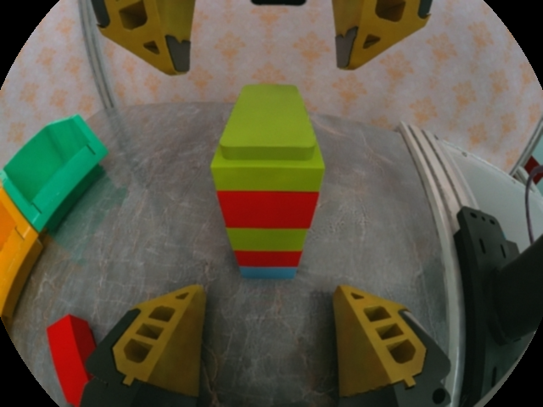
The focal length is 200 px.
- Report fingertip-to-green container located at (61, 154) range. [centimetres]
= 37.9
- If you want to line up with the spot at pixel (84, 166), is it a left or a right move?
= left
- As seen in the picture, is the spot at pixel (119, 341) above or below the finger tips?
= Below.
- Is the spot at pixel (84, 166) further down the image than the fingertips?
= No.
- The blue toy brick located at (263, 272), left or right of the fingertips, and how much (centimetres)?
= left by 0.3
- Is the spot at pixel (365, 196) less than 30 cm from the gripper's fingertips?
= Yes.
